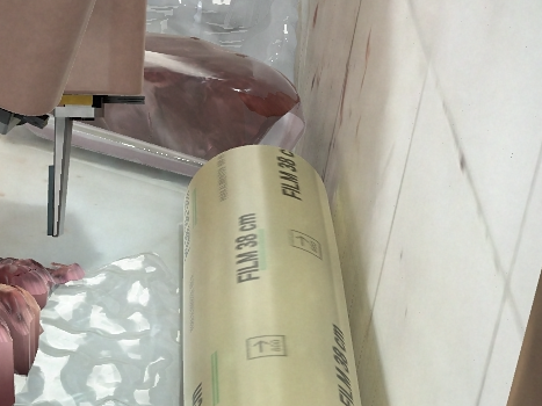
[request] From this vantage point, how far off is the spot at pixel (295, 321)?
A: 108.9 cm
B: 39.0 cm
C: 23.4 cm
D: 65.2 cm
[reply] A
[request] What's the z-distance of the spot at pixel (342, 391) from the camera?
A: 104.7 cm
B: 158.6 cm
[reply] A
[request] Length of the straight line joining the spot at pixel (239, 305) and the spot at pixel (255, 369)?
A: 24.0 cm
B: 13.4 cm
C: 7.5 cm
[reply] C
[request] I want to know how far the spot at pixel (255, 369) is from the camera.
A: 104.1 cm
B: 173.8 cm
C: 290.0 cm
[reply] A
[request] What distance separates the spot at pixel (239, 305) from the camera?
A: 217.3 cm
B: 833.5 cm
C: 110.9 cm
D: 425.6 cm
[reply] C
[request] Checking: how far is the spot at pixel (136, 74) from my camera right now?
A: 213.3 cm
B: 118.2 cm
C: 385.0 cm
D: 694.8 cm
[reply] B
